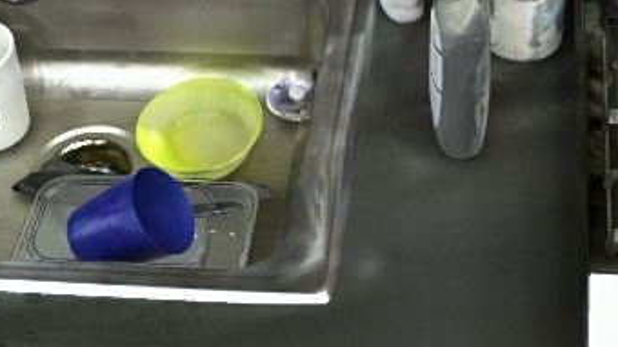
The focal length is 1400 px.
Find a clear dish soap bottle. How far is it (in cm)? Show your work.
Position in the image: (471, 48)
Endpoints: (430, 22), (488, 22)
Span in pixels = 488 − 430 = 58 px
True span ≈ 4.5 cm
Depth = focal length × true span ÷ span in pixels = 1400 × 4.5 ÷ 58 = 108.6 cm
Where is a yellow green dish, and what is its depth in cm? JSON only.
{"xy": [204, 126], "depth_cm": 139.6}
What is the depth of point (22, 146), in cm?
141.3
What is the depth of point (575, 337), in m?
1.044
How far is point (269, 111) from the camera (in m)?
1.416
